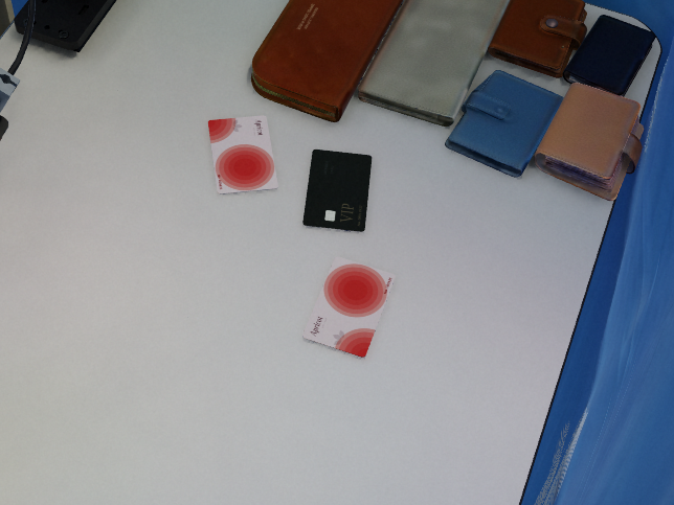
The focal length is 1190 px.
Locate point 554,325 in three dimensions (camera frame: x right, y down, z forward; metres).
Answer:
(0.180, 0.061, 0.995)

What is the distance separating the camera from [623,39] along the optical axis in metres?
1.167

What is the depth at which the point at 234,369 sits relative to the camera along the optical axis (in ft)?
3.125

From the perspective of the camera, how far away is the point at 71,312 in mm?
973

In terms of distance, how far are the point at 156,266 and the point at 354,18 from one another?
331mm

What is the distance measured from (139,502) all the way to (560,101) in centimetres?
54.1

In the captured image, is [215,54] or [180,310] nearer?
[180,310]

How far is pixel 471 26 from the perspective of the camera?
1.168 metres

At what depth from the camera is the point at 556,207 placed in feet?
3.494

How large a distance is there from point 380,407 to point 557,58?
0.411 metres

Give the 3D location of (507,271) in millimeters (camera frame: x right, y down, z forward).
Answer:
(145, 16, 1023)

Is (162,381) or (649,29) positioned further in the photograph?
(649,29)

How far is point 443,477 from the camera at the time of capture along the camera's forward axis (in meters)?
0.911

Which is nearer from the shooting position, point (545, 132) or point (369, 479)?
point (369, 479)

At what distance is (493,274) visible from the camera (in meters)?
1.020

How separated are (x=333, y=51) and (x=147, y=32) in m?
0.186

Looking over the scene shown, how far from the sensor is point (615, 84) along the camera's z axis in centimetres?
113.3
